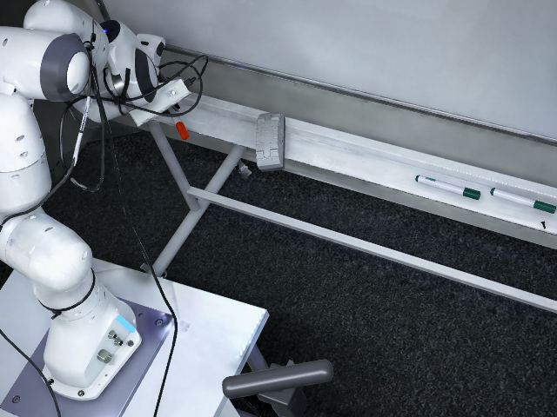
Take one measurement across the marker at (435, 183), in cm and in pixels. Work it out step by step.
Physical size ≈ 10.7 cm
Endpoints: (416, 178), (462, 191)
Size in pixels = √((462 - 416)² + (191 - 178)²) = 48 px
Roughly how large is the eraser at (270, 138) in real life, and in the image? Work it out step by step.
Physical size ≈ 13.7 cm
Endpoints: (270, 112), (270, 171)
Size in pixels = 171 - 112 = 59 px
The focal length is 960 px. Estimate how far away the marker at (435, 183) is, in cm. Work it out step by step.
Depth = focal length · physical size / size in pixels = 960 · 10.7 / 48 = 214.0 cm
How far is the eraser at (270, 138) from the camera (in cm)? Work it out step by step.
Depth = focal length · physical size / size in pixels = 960 · 13.7 / 59 = 222.9 cm
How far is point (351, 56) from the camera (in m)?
1.88
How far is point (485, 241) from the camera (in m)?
2.73
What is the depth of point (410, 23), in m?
1.73
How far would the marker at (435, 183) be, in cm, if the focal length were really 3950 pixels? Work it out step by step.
Depth = focal length · physical size / size in pixels = 3950 · 10.7 / 48 = 880.5 cm
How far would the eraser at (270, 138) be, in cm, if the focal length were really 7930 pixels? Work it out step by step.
Depth = focal length · physical size / size in pixels = 7930 · 13.7 / 59 = 1841.4 cm
